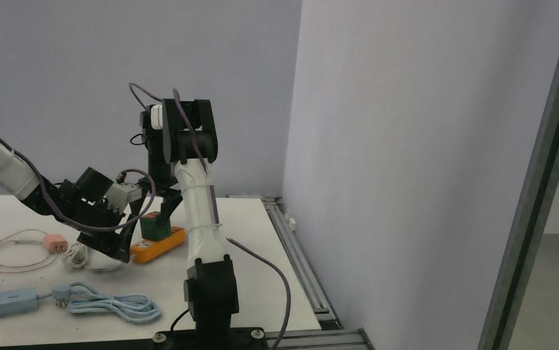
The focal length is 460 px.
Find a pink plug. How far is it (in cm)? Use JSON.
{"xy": [52, 241], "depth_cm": 110.4}
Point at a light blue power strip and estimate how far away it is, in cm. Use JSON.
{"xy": [13, 305], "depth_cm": 88.3}
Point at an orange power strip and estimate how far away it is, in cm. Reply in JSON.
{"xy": [137, 255], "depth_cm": 110.0}
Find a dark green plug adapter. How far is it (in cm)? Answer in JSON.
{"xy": [147, 223], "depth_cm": 113.7}
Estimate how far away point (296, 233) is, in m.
1.455
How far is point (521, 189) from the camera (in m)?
0.547
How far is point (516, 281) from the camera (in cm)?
59.0
